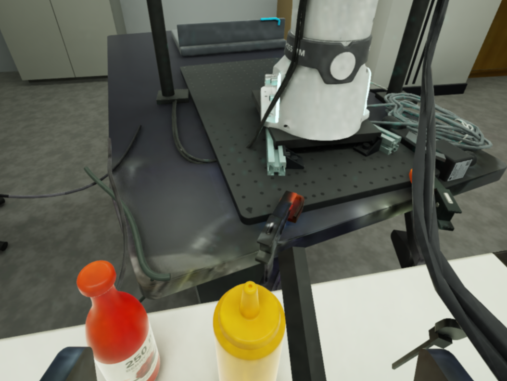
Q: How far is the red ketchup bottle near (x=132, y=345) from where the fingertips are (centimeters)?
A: The fingertips are 10.1 centimeters from the red ketchup bottle near (x=132, y=345).
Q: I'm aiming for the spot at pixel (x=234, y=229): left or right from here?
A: For the spot at pixel (x=234, y=229), it's left.
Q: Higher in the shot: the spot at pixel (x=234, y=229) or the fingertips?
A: In the shot, the spot at pixel (x=234, y=229) appears higher than the fingertips.
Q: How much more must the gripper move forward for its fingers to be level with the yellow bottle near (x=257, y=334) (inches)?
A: Around 1.3 inches to go.
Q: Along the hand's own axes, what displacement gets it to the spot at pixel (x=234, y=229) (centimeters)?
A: In the end effector's own frame, reaching the spot at pixel (x=234, y=229) takes a move of 1.5 centimeters to the left, 10.1 centimeters down and 24.7 centimeters forward.
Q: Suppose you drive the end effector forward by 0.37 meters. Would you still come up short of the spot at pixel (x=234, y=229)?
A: no
